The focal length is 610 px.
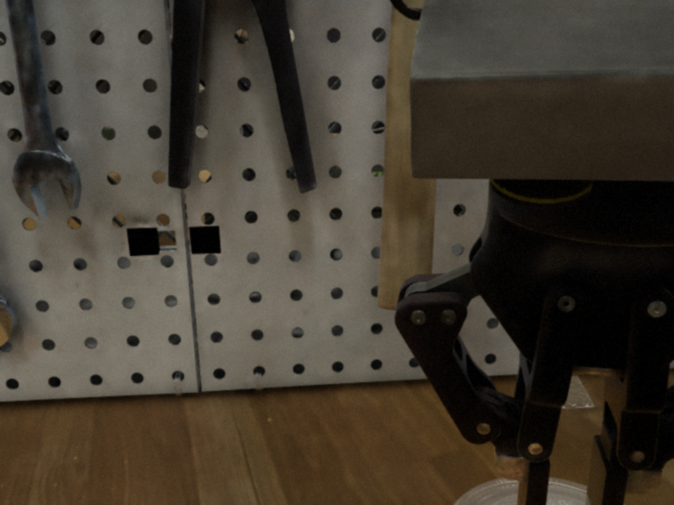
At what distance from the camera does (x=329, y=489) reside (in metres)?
0.308

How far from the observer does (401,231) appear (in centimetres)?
30.1

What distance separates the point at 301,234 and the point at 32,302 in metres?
0.166

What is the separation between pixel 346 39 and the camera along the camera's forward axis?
33.9 cm

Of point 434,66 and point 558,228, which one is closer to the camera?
point 434,66

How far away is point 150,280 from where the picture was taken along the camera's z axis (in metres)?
0.368

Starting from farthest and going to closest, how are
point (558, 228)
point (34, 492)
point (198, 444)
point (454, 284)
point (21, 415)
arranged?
point (21, 415)
point (198, 444)
point (34, 492)
point (454, 284)
point (558, 228)

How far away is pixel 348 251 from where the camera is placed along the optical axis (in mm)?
375

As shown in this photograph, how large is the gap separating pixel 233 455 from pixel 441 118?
0.280 meters

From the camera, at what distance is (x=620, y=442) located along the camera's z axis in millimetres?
206

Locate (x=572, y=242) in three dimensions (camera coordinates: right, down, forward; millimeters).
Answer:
(73, -3, 190)

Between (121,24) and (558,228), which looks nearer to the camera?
(558,228)

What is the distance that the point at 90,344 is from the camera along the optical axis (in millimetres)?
430

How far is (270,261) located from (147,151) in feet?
0.312

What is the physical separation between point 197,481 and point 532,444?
0.180 meters

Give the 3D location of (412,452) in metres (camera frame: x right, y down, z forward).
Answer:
(0.041, 0.110, 0.336)

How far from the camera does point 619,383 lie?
0.676 feet
